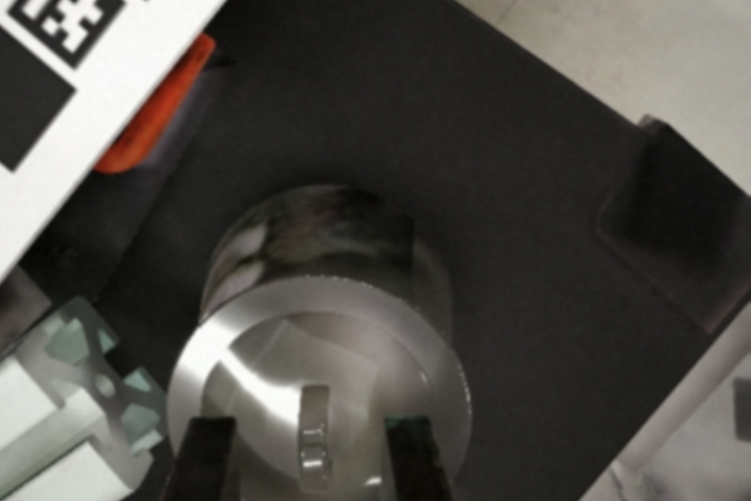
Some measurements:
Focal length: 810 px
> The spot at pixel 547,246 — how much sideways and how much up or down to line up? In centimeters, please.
6 cm to the right, 1 cm up
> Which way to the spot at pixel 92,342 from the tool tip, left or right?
left
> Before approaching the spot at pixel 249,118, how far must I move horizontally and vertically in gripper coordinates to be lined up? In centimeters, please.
2 cm to the left, 5 cm up
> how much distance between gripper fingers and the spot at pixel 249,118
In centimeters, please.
10 cm
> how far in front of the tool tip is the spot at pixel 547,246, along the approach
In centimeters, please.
9 cm
